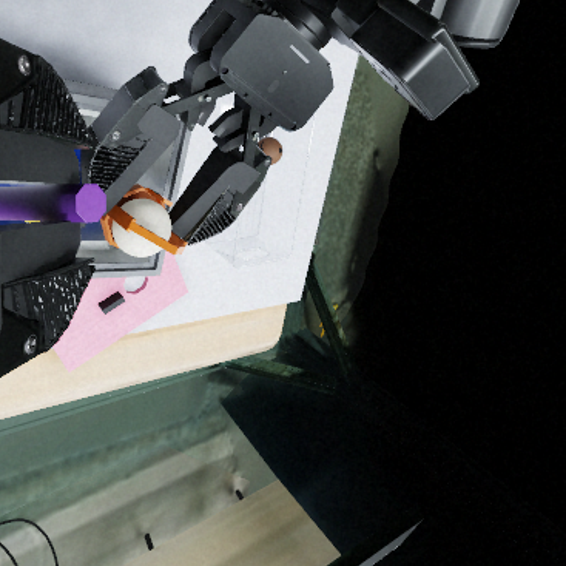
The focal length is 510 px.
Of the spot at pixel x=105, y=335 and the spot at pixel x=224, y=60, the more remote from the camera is the spot at pixel x=105, y=335.
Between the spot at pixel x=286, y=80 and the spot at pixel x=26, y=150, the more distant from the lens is the spot at pixel x=286, y=80.
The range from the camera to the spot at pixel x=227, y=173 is 342 mm.
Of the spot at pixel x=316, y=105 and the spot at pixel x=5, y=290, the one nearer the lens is the spot at pixel x=5, y=290.
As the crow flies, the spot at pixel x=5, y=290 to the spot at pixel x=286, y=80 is 223 mm.
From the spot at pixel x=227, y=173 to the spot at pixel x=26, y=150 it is 209 mm.
